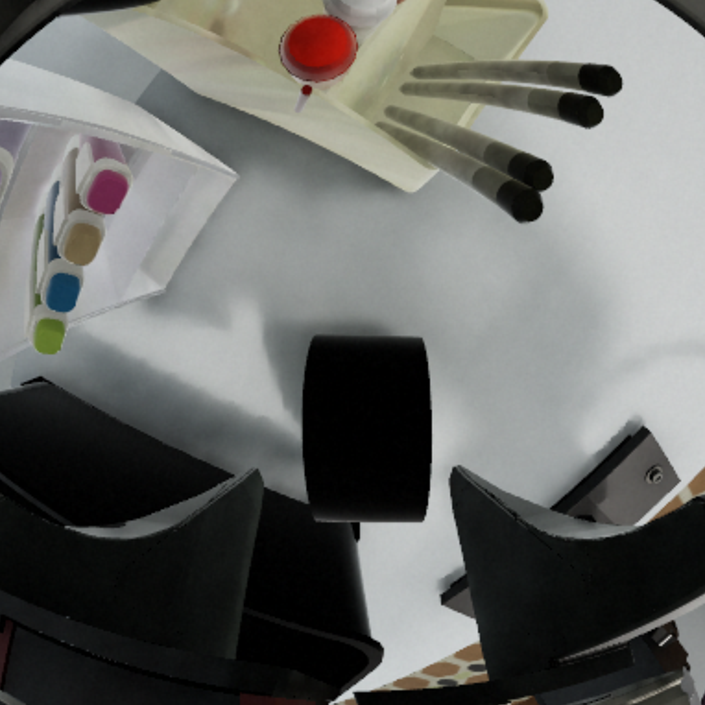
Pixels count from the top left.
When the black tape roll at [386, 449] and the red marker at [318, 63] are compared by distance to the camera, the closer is the red marker.
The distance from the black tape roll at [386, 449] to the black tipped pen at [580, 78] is 0.132m.
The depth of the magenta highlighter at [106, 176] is 0.080m.
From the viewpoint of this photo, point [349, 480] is 0.139m away.
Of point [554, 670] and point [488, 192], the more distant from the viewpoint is point [488, 192].
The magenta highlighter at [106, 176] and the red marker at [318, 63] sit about 0.060m from each other.
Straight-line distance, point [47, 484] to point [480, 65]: 0.251m.
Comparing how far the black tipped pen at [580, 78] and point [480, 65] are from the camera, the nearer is the black tipped pen at [580, 78].
